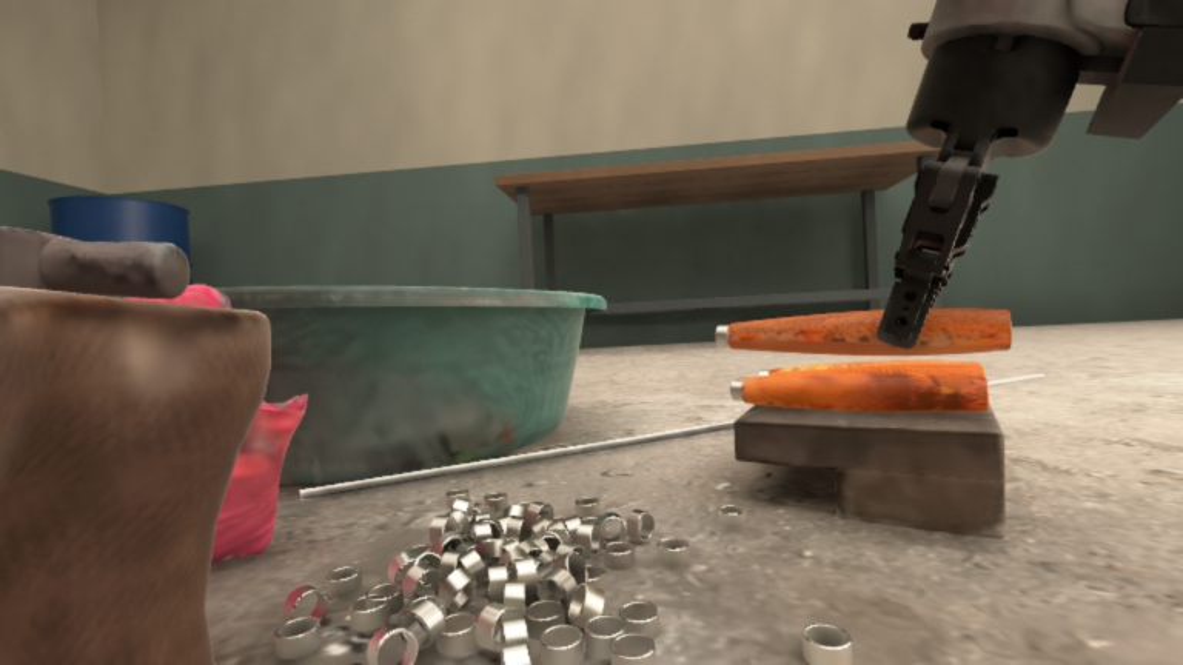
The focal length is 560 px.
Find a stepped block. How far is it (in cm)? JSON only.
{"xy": [957, 470], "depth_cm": 32.5}
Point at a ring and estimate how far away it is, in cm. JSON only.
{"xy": [288, 641], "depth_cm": 23.3}
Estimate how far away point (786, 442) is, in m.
0.377
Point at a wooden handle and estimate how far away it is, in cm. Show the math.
Position in the image: (801, 333)
Edge pixels: (863, 310), (863, 355)
Apparent size = 355 − 310 = 45 px
True size ≈ 2.9 cm
Depth = focal length × true size / apparent size = 560 × 2.9 / 45 = 36.1 cm
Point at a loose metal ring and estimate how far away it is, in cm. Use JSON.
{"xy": [319, 614], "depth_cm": 26.4}
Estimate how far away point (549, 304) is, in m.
0.552
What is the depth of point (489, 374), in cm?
54.5
